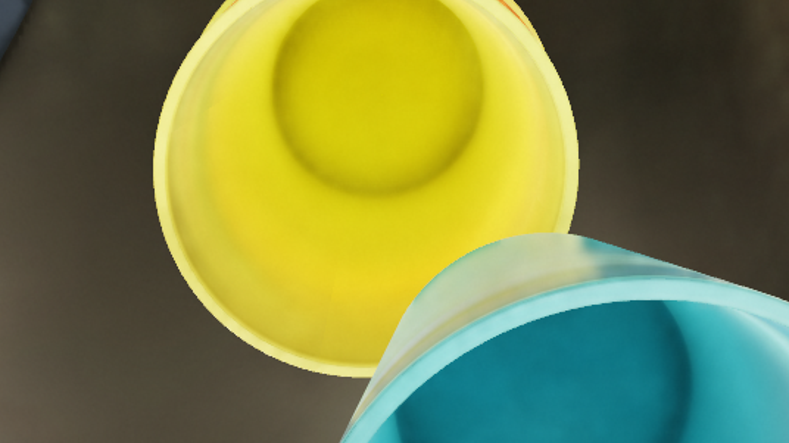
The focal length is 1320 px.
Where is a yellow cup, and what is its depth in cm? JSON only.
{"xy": [393, 96], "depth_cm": 31.9}
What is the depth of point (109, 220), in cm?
37.2
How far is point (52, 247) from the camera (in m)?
0.376
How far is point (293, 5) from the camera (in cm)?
28.0
